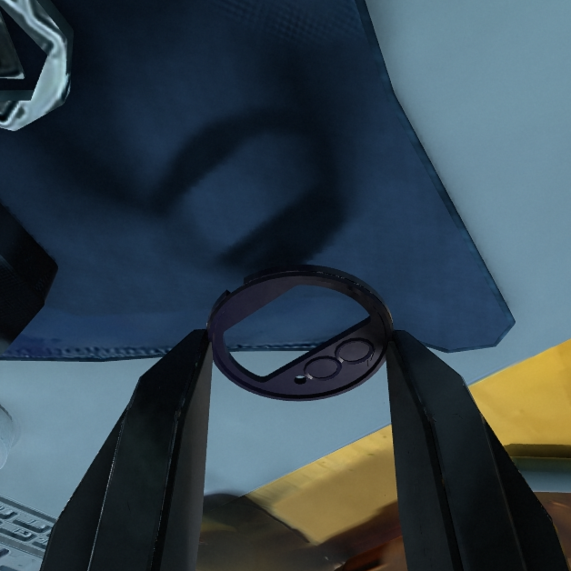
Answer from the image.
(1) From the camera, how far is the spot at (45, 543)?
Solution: 225 mm
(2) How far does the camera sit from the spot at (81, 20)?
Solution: 98 mm
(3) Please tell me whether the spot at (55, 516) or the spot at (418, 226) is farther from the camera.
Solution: the spot at (55, 516)
